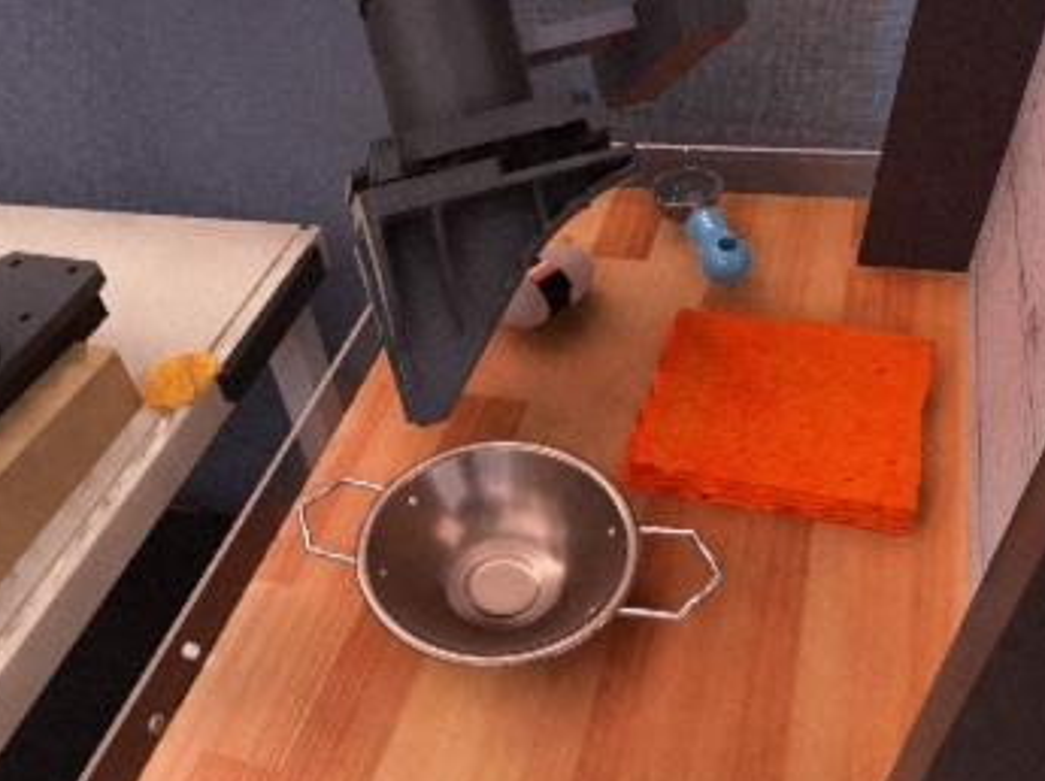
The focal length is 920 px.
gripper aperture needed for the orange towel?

10.7 cm

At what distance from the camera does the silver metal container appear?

36.2 cm

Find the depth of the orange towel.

36.8 cm

